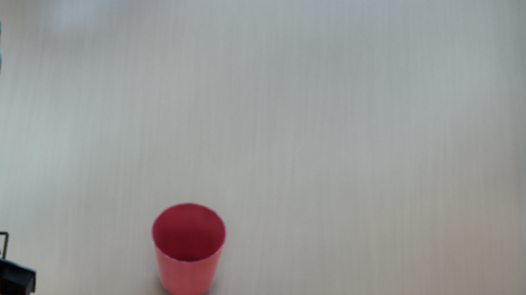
Can I get the width of the pink cup at pixel [177, 227], in m? Answer: About 0.07 m.
Give me the range from the camera to the pink cup at pixel [177, 227]. I need it in m. Answer: About 2.05 m.
